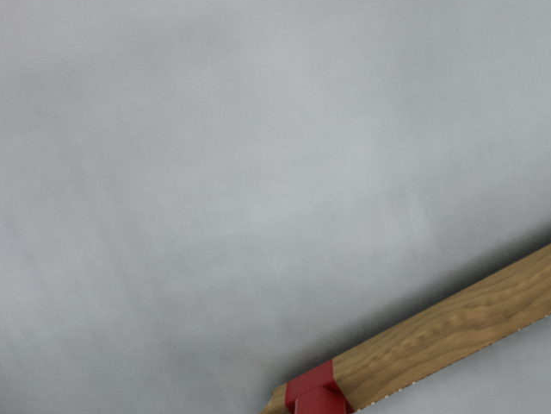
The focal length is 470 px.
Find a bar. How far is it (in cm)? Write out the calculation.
Location: (474, 318)
Edge pixels: (444, 299), (472, 353)
Size in the image = √((472 − 444)² + (353 − 299)²) = 61 px
True size ≈ 2.1 cm
Depth = focal length × true size ÷ size in the image = 470 × 2.1 ÷ 61 = 16.2 cm
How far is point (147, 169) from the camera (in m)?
0.17
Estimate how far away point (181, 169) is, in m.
0.17
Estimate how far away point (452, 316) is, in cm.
15.7
